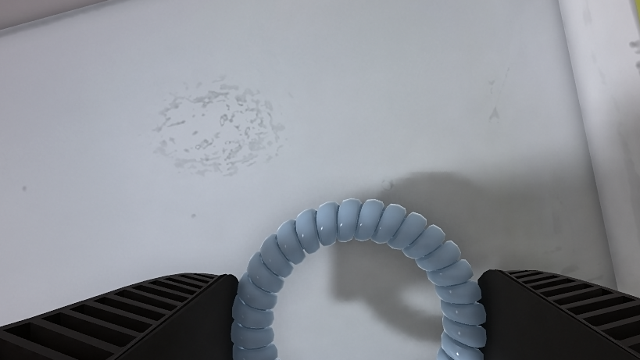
**Say the depth of the spot at x=268, y=101. Answer in millimetres.**
110 mm

**Camera distance of the spot at x=452, y=1? Answer in millimetres.**
103 mm

**Quick one: depth of the spot at x=441, y=77? Answer in millimetres.**
104 mm

